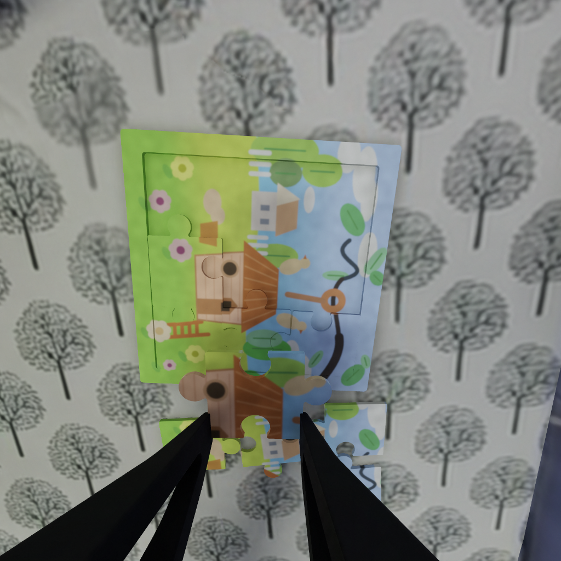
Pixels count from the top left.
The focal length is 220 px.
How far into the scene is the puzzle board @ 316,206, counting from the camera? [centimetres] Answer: About 12cm.
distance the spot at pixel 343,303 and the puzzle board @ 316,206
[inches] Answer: ~2in
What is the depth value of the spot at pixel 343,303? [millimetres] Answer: It's roughly 135mm from the lens.
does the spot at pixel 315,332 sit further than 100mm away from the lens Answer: yes
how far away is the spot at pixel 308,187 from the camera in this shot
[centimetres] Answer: About 12cm.
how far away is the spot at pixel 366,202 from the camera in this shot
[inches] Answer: Its depth is about 5in.
